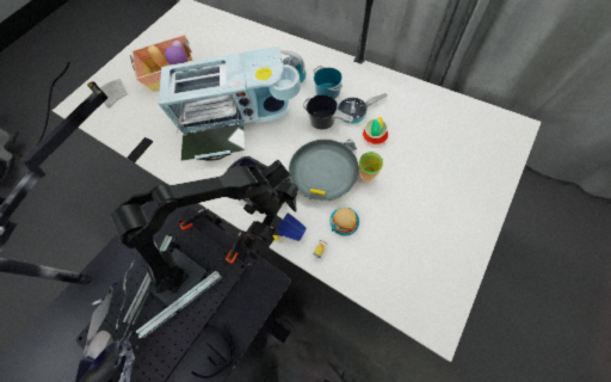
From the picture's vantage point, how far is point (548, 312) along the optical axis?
4.722ft

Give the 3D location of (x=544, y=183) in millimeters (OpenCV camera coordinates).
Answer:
(1447, -47, 1724)

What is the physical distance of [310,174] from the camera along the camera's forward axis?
1042 mm

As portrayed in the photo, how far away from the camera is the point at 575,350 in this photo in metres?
1.363

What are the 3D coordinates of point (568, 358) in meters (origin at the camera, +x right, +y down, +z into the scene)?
(1.248, 0.795, 1.352)

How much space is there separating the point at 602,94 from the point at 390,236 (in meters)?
1.205

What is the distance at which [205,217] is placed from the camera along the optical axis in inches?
39.56

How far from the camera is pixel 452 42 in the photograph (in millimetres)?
1444

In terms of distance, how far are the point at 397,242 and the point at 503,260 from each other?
1036 millimetres

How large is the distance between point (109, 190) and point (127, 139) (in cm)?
101.3

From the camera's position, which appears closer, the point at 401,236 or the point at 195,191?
the point at 195,191

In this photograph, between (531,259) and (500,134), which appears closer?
(500,134)

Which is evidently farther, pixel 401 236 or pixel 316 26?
pixel 316 26

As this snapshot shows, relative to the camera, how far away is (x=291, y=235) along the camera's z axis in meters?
0.905

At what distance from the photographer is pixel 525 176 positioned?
1754 millimetres

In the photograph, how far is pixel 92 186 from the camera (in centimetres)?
200.0

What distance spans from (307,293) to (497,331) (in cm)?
96.9
